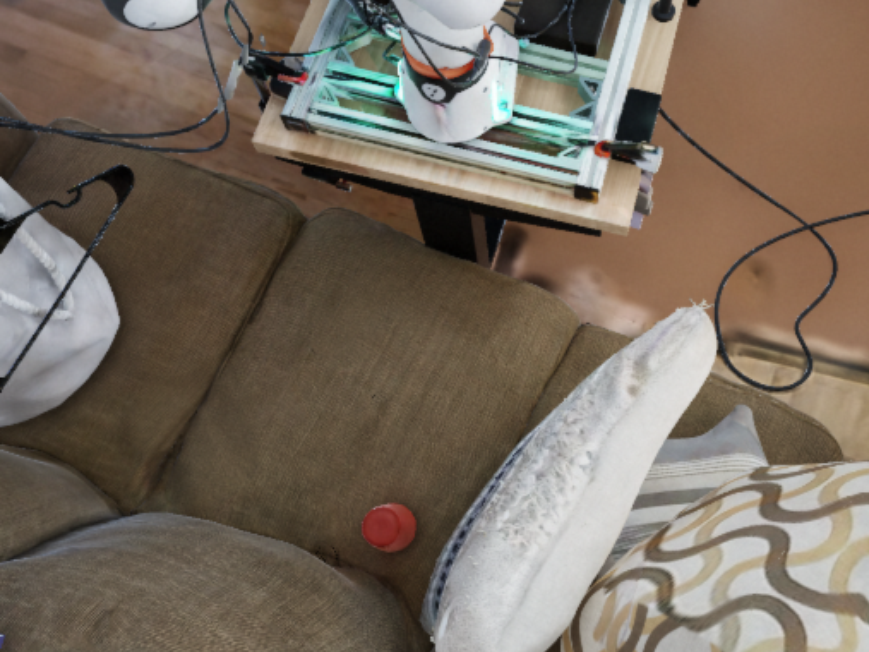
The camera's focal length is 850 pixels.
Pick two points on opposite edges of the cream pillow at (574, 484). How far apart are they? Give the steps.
True size ≈ 17.4 cm
Endpoints: (514, 448), (627, 516)
Size in pixels = √((627 − 514)² + (516 − 448)²) = 132 px
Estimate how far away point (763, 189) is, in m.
2.152
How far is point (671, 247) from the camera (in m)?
2.091
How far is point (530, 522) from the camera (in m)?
1.007
